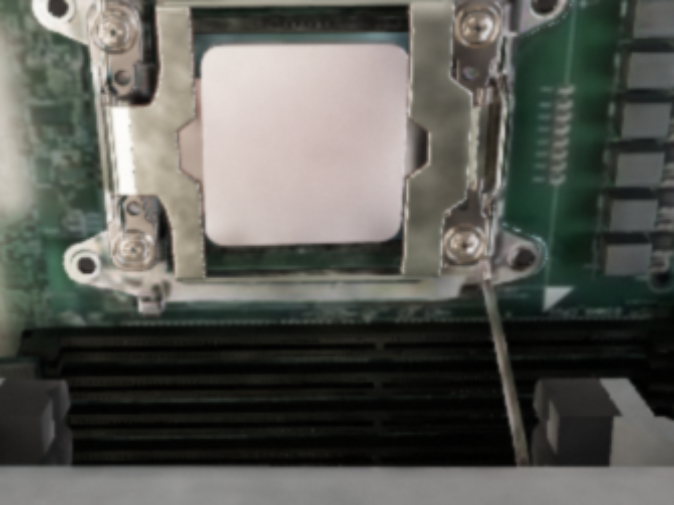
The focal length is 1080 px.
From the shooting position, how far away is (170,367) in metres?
0.243

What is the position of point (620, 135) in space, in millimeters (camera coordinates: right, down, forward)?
(57, -23, 216)

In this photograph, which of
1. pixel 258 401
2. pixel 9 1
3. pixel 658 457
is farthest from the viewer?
pixel 258 401

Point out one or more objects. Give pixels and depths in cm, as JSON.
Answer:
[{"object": "silver processor chip", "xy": [324, 131], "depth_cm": 21.3}]

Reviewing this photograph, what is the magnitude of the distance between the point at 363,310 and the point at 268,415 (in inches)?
1.29

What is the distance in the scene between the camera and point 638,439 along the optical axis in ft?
0.519

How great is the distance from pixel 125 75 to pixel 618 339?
0.397 ft

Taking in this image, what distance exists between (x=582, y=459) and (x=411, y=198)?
0.237ft

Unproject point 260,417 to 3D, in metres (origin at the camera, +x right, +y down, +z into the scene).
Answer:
(-0.017, 0.038, 0.246)

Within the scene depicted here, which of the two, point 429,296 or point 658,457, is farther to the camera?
point 429,296

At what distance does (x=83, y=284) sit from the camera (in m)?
0.234

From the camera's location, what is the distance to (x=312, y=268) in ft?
0.763

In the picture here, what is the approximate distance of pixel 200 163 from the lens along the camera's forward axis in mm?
217

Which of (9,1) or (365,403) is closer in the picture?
(9,1)

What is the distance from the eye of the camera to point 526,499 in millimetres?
120

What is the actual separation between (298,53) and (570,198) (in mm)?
67

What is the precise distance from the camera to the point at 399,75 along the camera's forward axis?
0.684 ft

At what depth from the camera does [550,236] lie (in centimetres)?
23.3
